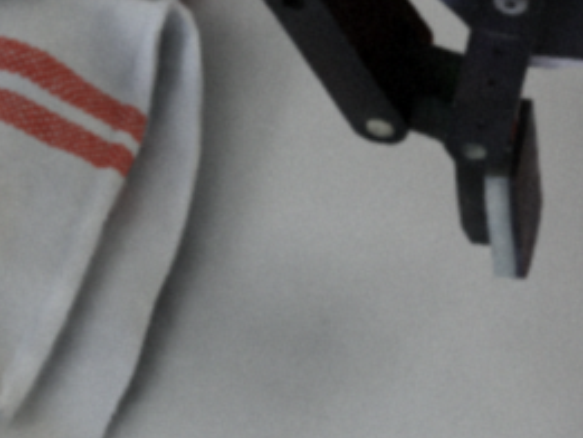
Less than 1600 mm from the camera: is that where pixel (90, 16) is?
yes

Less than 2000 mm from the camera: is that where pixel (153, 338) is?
yes

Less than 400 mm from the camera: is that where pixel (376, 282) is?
no

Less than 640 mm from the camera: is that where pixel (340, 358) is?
no

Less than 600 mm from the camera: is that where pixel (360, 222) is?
no

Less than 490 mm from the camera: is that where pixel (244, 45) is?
no

